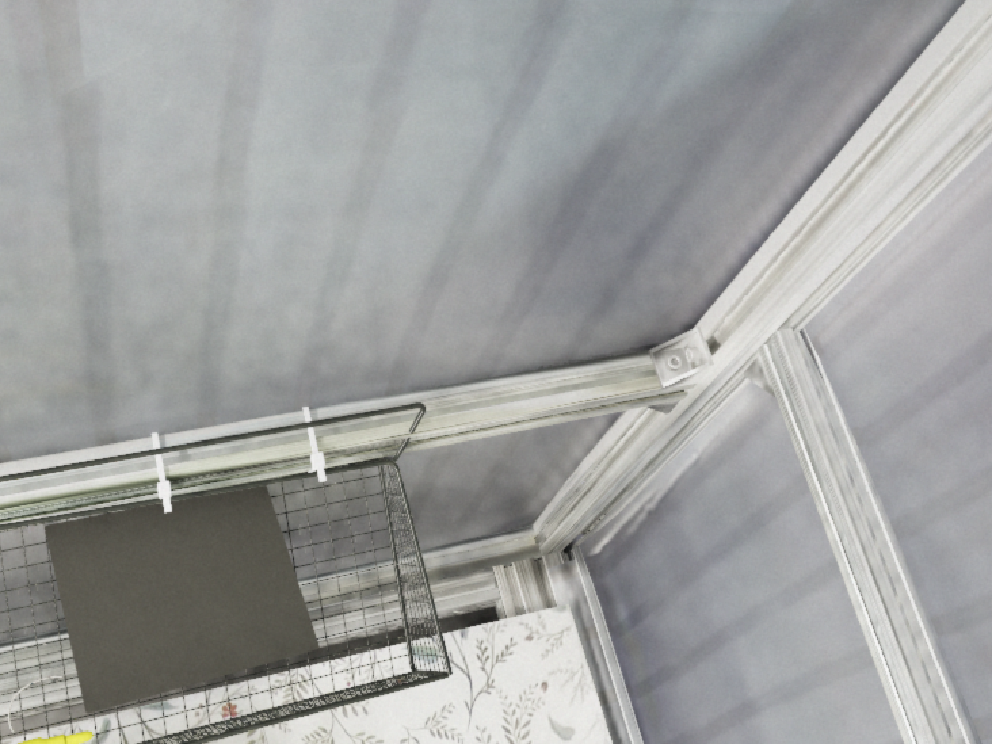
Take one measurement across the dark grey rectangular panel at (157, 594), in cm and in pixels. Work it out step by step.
Real size ≈ 13.9 cm
Opposite edges: (65, 620), (289, 557)
Size in pixels = √((289 − 65)² + (620 − 557)²) = 233 px
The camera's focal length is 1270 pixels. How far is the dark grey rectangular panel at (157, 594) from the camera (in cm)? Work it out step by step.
Depth = focal length × real size ÷ size in pixels = 1270 × 13.9 ÷ 233 = 75.8 cm
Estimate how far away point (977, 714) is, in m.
0.680
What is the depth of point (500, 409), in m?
0.801
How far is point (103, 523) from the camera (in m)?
0.789
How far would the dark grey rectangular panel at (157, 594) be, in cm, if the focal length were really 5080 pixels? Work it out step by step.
Depth = focal length × real size ÷ size in pixels = 5080 × 13.9 ÷ 233 = 303.1 cm
